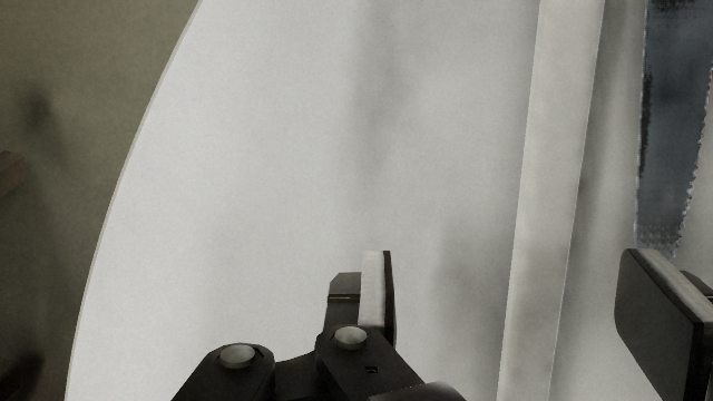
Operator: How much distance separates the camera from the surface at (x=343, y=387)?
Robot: 11 cm.
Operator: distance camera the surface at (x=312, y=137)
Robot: 20 cm.
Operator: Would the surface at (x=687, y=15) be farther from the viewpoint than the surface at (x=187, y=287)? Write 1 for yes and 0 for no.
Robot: 0
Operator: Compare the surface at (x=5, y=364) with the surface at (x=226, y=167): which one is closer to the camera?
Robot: The surface at (x=226, y=167).
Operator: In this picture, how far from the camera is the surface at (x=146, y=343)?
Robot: 23 cm.
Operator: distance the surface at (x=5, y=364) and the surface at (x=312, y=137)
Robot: 111 cm.
